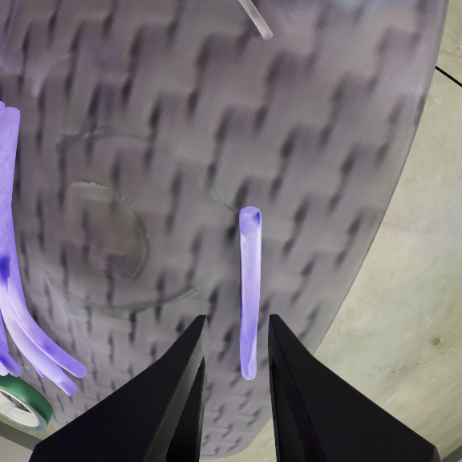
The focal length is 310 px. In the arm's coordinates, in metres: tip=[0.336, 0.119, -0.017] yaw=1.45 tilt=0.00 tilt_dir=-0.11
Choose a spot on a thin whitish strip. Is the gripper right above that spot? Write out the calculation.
Thin whitish strip: pixel (266, 34)
Spot straight below the gripper: (238, 310)
Gap right in the image ≈ 0.010 m
Gap up in the image ≈ 0.095 m
Image right, in the arm's axes = (cos(yaw), sin(yaw)) = (cos(1.45), sin(1.45)) = (0.121, 0.993)
Image up, in the arm's axes = (-sin(yaw), cos(yaw)) = (-0.993, 0.121)
Move = gap right · image right + gap up · image up = 0.010 · (0.121, 0.993) + 0.095 · (-0.993, 0.121) = (-0.093, 0.021) m
New position = tip + move = (0.336, 0.119) + (-0.093, 0.021) = (0.243, 0.140) m
Length of the move = √((-0.093)² + 0.021²) = 0.095 m
Lined up (within 0.02 m)? 0.095 ≥ 0.02, so no
